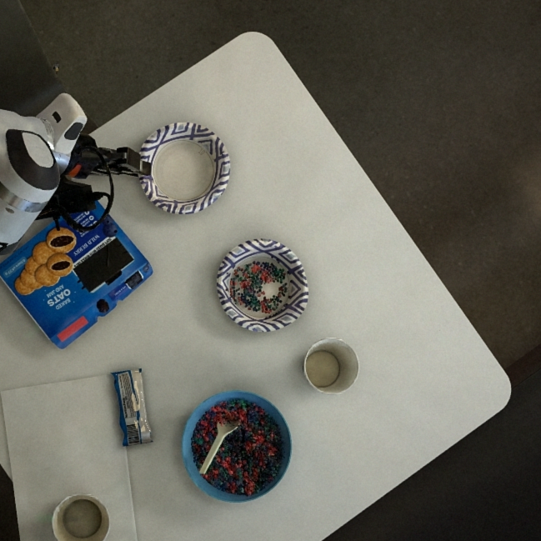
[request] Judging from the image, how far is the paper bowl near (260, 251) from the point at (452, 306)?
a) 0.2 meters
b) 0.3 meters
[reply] b)
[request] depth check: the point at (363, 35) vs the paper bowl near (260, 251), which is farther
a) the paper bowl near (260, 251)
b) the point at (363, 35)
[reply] b)
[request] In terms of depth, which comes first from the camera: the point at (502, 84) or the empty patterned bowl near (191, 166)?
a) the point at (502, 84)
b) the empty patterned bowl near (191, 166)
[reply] b)
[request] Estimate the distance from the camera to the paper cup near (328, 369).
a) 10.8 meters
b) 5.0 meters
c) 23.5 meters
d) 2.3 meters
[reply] d)
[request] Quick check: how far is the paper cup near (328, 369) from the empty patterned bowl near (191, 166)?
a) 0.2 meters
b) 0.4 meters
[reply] b)
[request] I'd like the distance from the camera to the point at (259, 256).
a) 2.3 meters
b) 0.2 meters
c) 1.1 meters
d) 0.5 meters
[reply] a)
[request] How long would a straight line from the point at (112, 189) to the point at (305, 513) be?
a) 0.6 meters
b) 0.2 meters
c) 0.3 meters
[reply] a)
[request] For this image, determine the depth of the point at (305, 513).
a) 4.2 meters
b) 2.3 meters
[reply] b)
